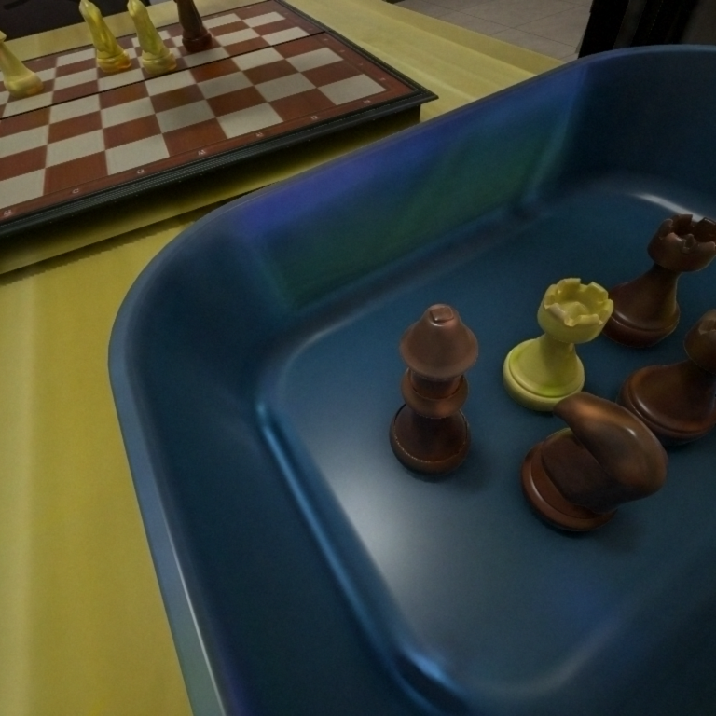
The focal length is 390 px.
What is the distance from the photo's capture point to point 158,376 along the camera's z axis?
0.095 meters

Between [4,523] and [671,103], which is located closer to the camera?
[4,523]

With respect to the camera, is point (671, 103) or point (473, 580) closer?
point (473, 580)

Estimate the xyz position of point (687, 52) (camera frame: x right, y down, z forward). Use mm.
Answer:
(131, -122, 155)

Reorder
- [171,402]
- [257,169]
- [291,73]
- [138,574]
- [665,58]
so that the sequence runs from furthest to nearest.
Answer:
1. [291,73]
2. [257,169]
3. [665,58]
4. [138,574]
5. [171,402]

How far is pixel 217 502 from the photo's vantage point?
0.263ft

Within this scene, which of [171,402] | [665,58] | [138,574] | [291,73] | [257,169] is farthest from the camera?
[291,73]

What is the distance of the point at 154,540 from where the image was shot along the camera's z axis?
0.207ft

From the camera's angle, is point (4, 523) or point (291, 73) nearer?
point (4, 523)

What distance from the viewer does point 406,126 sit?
252mm

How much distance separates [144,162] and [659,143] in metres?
0.264

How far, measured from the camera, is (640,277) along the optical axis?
13.2 centimetres

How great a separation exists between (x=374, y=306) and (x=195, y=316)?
0.075 m

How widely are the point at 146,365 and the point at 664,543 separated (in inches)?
5.59

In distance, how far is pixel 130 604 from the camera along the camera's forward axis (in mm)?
112

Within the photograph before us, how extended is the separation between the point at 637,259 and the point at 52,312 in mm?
273

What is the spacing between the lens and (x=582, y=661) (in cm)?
9.2

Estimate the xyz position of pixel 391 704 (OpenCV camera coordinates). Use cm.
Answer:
(0.7, 7.4, 8.3)

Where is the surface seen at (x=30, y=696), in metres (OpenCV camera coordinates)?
(-0.086, 0.089, 0.102)

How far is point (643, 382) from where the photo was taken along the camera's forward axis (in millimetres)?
118

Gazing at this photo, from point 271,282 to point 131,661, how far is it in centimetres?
11.9

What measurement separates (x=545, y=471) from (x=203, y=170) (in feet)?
0.718

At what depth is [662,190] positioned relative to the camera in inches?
7.28
